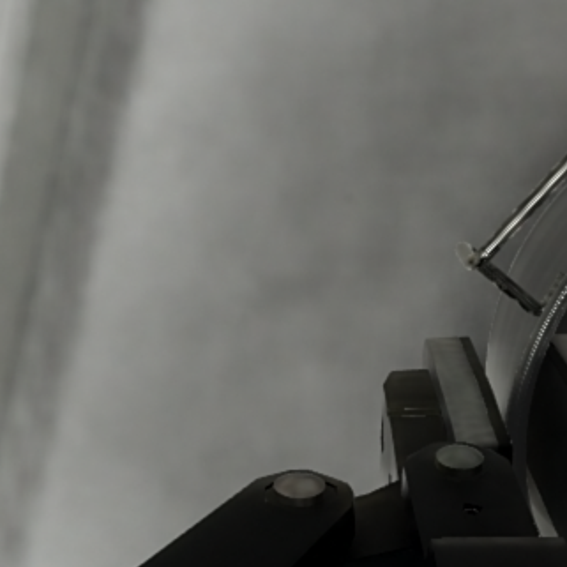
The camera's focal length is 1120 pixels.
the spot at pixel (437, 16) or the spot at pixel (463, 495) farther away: the spot at pixel (437, 16)
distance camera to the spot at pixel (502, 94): 7.3 inches
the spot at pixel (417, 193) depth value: 7.5 inches
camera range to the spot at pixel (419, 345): 7.9 inches
